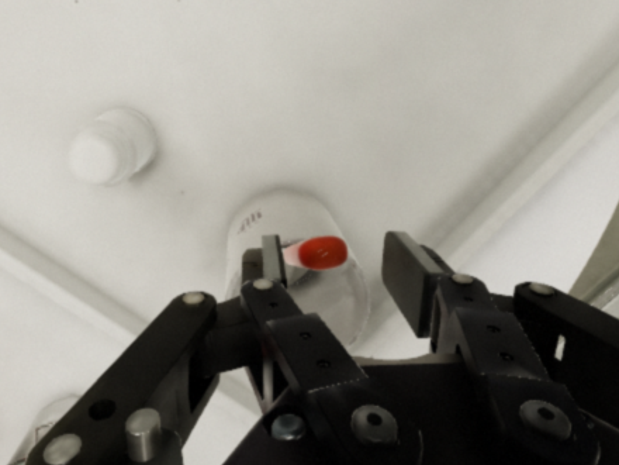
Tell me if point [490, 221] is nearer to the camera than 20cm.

no

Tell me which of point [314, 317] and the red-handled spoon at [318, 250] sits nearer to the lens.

point [314, 317]

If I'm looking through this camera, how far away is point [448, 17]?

approx. 29.9cm

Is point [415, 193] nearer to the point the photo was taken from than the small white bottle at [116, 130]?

no

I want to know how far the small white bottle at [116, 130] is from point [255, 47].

approx. 10.7cm

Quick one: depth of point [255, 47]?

approx. 28.4cm

